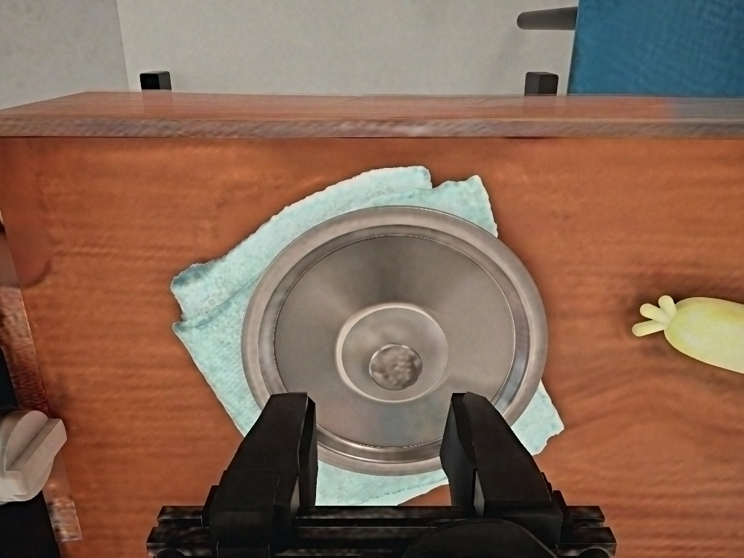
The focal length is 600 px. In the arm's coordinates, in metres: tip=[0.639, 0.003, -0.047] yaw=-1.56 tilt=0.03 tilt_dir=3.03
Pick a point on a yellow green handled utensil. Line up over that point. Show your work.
Yellow green handled utensil: pixel (721, 324)
Going straight down, the gripper lands at: (381, 385)
Gap right in the image: about 0.103 m
Gap up in the image: about 0.023 m
Image right, in the arm's axes = (cos(yaw), sin(yaw)) = (cos(-1.56), sin(-1.56)) = (0.011, -1.000)
Image up, in the arm's axes = (-sin(yaw), cos(yaw)) = (1.000, 0.011)
Move = gap right * image right + gap up * image up = 0.103 * (0.011, -1.000) + 0.023 * (1.000, 0.011) = (0.024, -0.103) m
Target = tip + move = (0.639, 0.003) + (0.024, -0.103) = (0.663, -0.100) m
Distance to move = sqrt(0.024^2 + (-0.103)^2) = 0.106 m
Lined up before moving (within 0.02 m)? 0.106 >= 0.02, so no
